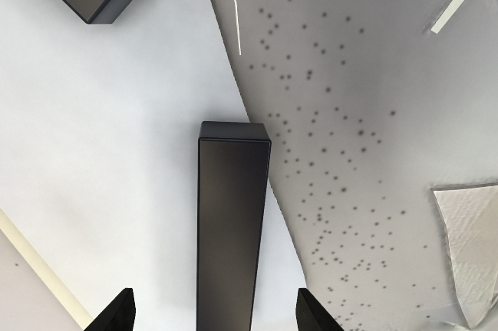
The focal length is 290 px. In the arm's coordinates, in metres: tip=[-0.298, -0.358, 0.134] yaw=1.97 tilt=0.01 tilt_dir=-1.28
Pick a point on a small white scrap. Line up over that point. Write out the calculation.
Small white scrap: pixel (479, 248)
Going straight down, the gripper lands at: (217, 230)
Gap right in the picture ≈ 0.170 m
Gap up in the picture ≈ -0.035 m
Picture right, in the arm's axes = (cos(yaw), sin(yaw)) = (cos(1.97), sin(1.97)) = (-0.389, 0.921)
Picture up, in the arm's axes = (-sin(yaw), cos(yaw)) = (-0.921, -0.389)
Move = gap right × picture right + gap up × picture up = 0.170 × (-0.389, 0.921) + (-0.035) × (-0.921, -0.389) = (-0.034, 0.170) m
Target = tip + move = (-0.298, -0.358) + (-0.034, 0.170) = (-0.332, -0.188) m
Length of the move = √((-0.034)² + 0.170²) = 0.173 m
Lined up to begin with (within 0.02 m)? 0.173 ≥ 0.02, so no
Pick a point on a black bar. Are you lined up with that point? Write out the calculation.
Black bar: pixel (228, 214)
Going straight down, the gripper lands at: (217, 230)
Gap right in the picture ≈ 0.006 m
Gap up in the picture ≈ 0.011 m
Picture right, in the arm's axes = (cos(yaw), sin(yaw)) = (cos(1.97), sin(1.97)) = (-0.389, 0.921)
Picture up, in the arm's axes = (-sin(yaw), cos(yaw)) = (-0.921, -0.389)
Move = gap right × picture right + gap up × picture up = 0.006 × (-0.389, 0.921) + 0.011 × (-0.921, -0.389) = (-0.012, 0.001) m
Target = tip + move = (-0.298, -0.358) + (-0.012, 0.001) = (-0.310, -0.357) m
Length of the move = √((-0.012)² + 0.001²) = 0.012 m
Lined up (within 0.02 m)? 0.012 < 0.02, so yes
